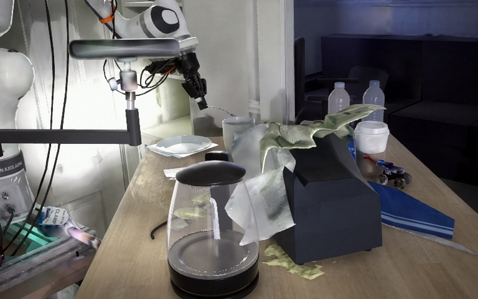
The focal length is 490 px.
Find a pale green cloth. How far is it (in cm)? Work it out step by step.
Position in the image: (285, 132)
Endpoints: (259, 150), (385, 107)
Span in the image = sqrt((385 - 259)**2 + (150 - 107)**2) = 133 px
Real span ~ 23.4 cm
Distance from the camera = focal length * real span / span in the image = 490 * 23.4 / 133 = 86.2 cm
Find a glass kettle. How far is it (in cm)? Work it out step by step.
Position in the image: (197, 261)
Endpoints: (209, 152), (214, 296)
Span in the image = sqrt((214 - 209)**2 + (296 - 152)**2) = 144 px
Real span ~ 23.5 cm
Distance from the camera = focal length * real span / span in the image = 490 * 23.5 / 144 = 80.0 cm
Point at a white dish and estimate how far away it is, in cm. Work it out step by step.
Position in the image: (192, 144)
Endpoints: (155, 147), (211, 142)
Span in the image = sqrt((211 - 155)**2 + (147 - 142)**2) = 56 px
Real span ~ 17.2 cm
Distance from the camera = focal length * real span / span in the image = 490 * 17.2 / 56 = 150.5 cm
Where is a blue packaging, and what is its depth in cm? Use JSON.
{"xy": [397, 204], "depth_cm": 98.7}
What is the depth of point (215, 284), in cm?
76.1
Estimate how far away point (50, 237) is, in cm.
108.1
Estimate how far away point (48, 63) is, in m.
1.868
